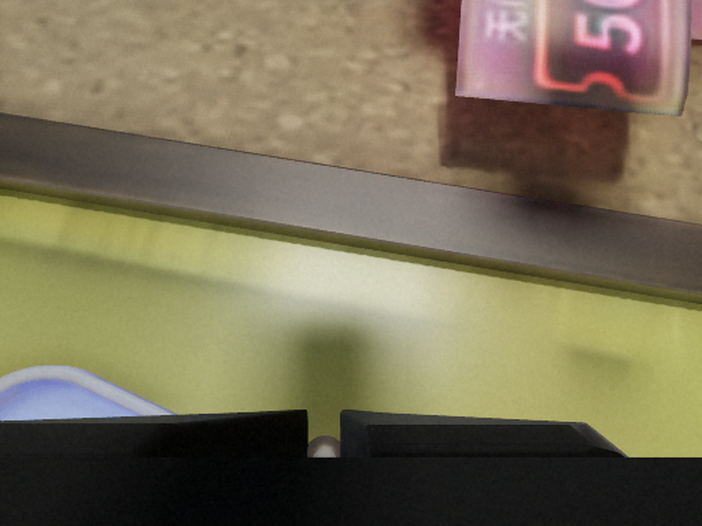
the spot at [662, 165] observed depth (centimeters) = 16.4
the spot at [366, 65] observed depth (centimeters) = 17.5
the spot at [47, 91] observed depth (centimeters) = 17.3
the spot at [78, 151] observed depth (centimeters) = 16.1
the spot at [56, 66] observed depth (centimeters) = 17.6
the spot at [206, 151] observed depth (centimeters) = 16.1
